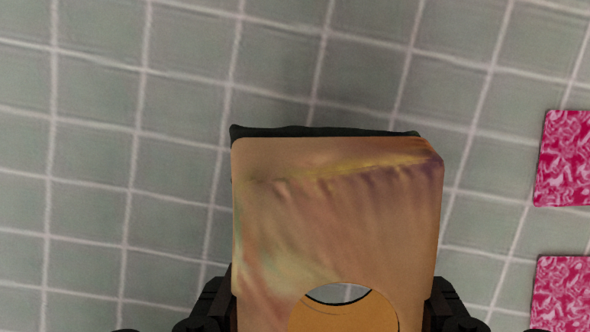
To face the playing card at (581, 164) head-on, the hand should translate 15 centimeters to the right and 2 centimeters up.
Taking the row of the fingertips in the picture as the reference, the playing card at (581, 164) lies above it.
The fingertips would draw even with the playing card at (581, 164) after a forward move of 11 centimeters.
